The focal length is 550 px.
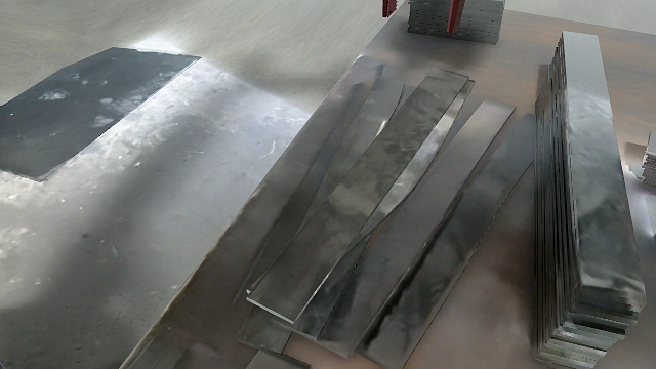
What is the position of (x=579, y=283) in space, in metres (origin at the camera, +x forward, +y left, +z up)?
(0.442, -0.203, -0.080)

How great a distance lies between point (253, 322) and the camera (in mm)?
550

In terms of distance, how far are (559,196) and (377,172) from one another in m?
0.210

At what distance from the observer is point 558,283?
0.502 meters

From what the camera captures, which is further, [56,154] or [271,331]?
[56,154]

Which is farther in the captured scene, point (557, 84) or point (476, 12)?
point (476, 12)

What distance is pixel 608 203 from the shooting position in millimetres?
506

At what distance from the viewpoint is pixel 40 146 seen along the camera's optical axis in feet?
6.202

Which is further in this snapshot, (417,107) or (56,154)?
(56,154)

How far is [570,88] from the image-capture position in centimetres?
66.2

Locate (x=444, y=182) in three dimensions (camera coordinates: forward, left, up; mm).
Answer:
(715, -152, 2)

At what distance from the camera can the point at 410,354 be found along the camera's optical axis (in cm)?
52.6

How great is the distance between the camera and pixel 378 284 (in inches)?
23.03

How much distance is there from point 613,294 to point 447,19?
0.725m

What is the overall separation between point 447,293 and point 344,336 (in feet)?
0.407

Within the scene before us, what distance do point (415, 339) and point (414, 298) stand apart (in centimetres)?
5.0

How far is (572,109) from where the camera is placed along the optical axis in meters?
0.627

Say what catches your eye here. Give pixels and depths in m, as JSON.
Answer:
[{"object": "dark rectangular mat", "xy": [30, 146], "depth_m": 1.890}, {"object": "flat grey strip", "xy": [434, 98], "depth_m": 0.787}, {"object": "dark grey strip", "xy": [346, 333], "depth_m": 0.538}]
